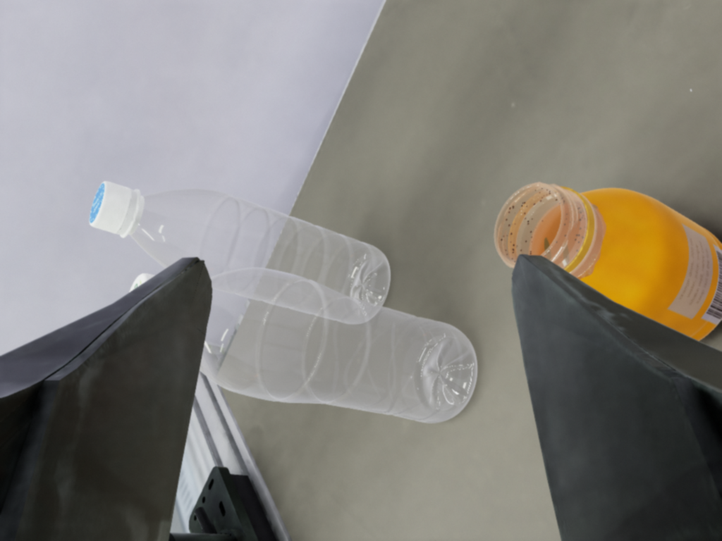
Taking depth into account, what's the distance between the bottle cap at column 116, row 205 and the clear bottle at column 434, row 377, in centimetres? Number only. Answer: 21.8
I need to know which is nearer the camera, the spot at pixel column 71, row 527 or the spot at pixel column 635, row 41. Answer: spot at pixel column 71, row 527
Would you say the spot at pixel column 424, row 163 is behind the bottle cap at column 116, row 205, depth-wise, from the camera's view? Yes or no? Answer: yes
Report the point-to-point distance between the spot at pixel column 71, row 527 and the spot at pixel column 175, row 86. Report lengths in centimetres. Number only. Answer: 61.7
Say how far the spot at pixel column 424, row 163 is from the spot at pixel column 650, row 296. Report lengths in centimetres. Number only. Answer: 27.2
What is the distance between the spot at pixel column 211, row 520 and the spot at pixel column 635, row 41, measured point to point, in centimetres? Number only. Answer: 49.7
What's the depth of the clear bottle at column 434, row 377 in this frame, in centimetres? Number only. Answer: 36.9
